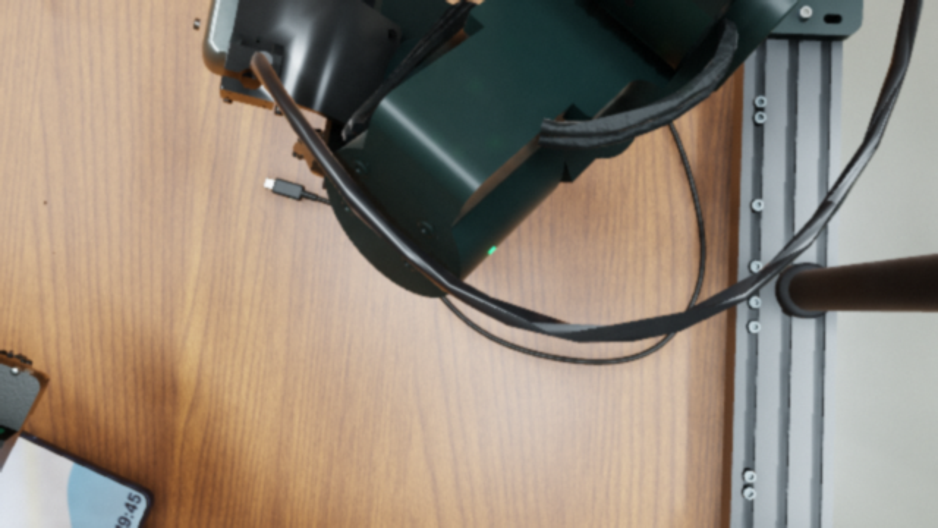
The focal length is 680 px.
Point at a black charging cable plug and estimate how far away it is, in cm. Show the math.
Location: (276, 185)
Edges: (264, 182), (316, 197)
Size in the image = sqrt((316 - 264)^2 + (197 - 182)^2) = 54 px
True size ≈ 4.0 cm
Distance from the camera = focal length * true size / size in the image = 680 * 4.0 / 54 = 50.4 cm
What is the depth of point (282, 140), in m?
0.481
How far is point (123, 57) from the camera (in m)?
0.493
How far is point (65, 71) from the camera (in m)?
0.495
